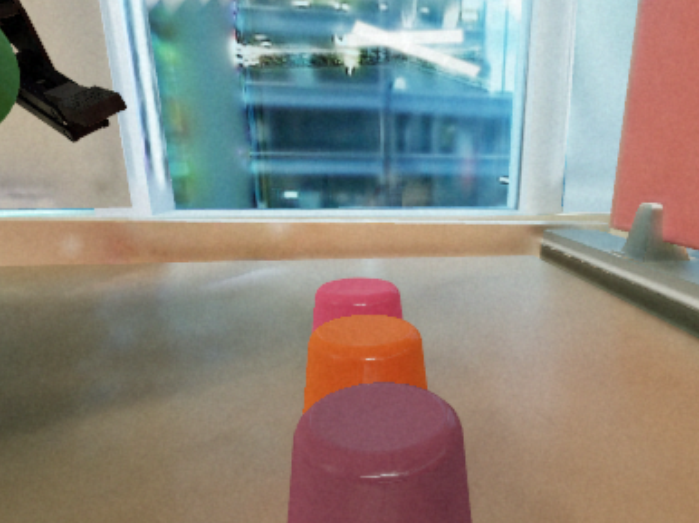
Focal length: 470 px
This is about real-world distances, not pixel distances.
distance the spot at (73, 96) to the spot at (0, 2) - 2.3 inches
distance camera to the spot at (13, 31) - 10.3 inches
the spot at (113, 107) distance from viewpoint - 9.0 inches
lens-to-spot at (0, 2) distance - 9.8 inches
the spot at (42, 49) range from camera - 10.1 inches
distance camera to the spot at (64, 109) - 9.0 inches
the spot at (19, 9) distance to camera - 9.5 inches
